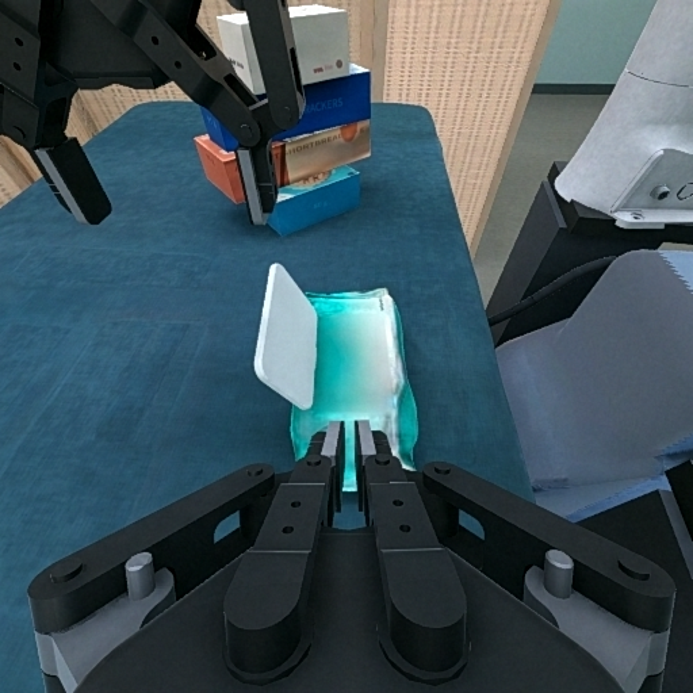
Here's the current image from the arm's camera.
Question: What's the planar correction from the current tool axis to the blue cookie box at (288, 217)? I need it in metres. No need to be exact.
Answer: Move 0.08m left and 0.17m up.

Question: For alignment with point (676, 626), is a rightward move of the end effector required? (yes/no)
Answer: yes

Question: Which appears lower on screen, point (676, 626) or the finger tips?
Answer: Point (676, 626) is lower in the image.

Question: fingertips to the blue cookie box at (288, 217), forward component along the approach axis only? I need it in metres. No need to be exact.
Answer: Something like 0.33m.

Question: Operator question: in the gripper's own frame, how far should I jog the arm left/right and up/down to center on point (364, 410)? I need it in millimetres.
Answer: It's 11mm right and 20mm down in the gripper's frame.

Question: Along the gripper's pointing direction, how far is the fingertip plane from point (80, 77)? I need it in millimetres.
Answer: Roughly 6mm.

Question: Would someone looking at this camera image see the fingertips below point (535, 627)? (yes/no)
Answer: No.

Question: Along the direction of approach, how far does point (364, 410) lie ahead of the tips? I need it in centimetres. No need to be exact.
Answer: Point (364, 410) is 10cm ahead.

